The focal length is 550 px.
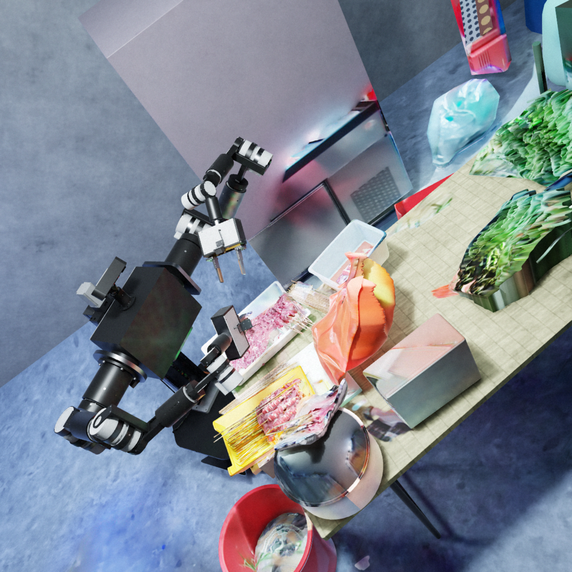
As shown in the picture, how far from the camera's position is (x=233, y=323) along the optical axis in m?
1.627

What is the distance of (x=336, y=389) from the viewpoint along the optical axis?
1634 millimetres

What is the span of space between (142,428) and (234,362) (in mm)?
584

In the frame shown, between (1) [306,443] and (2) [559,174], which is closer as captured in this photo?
(1) [306,443]

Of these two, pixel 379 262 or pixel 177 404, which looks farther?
pixel 379 262

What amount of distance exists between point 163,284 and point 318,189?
1.132 metres

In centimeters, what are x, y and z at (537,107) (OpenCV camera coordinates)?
(90.3, -64.2, 199.0)

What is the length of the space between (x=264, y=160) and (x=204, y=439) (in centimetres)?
125.5

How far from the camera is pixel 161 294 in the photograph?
2008 millimetres

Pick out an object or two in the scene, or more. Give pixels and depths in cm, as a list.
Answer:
- box [432,376]: 148.0 cm
- red plastic bag [354,315]: 154.5 cm

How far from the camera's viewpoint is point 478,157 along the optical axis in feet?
7.033

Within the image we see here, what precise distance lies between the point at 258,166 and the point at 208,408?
1159mm

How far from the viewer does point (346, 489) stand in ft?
4.686

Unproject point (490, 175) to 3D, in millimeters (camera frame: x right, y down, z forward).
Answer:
(760, -409, 2058)

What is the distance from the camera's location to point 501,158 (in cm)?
207.3

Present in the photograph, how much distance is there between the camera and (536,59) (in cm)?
198.2

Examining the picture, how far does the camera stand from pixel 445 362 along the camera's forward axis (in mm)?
1470

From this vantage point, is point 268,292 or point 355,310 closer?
point 355,310
